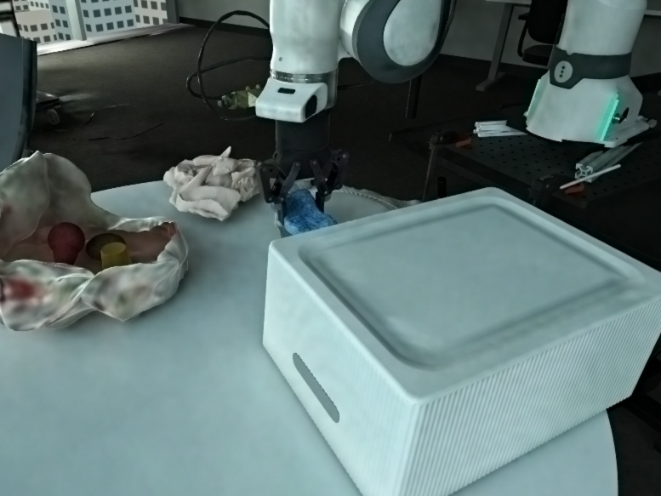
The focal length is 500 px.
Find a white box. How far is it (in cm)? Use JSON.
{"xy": [541, 322], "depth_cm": 47.3}
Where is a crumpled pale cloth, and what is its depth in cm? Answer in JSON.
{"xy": [199, 188], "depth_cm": 91.9}
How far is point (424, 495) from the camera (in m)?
0.471
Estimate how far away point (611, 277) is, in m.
0.534
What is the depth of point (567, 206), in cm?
76.8
